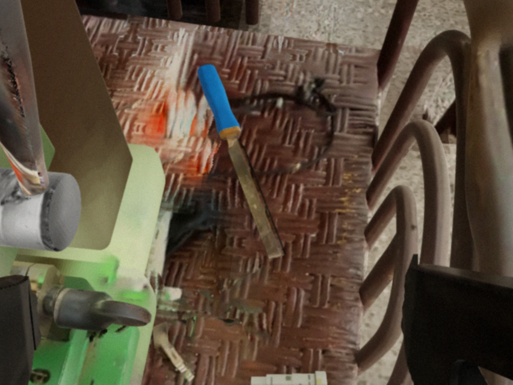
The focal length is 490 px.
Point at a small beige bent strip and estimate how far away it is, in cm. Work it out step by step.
Position in the image: (182, 366)
Opposite edges: (155, 325), (177, 368)
Apparent size = √((177 − 155)² + (368 − 325)²) = 48 px
Actual size ≈ 3.9 cm
Depth = focal length × actual size / apparent size = 490 × 3.9 / 48 = 39.8 cm
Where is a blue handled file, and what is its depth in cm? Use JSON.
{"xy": [213, 83], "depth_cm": 53.2}
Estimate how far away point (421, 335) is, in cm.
7.3
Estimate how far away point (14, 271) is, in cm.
29.1
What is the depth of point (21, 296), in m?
0.075
